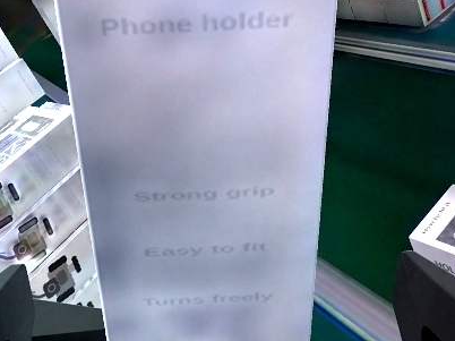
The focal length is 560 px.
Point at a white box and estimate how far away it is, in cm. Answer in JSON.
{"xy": [190, 258], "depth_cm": 10.2}
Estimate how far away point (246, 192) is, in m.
0.10
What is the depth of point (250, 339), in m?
0.11
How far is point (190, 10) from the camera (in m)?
0.08
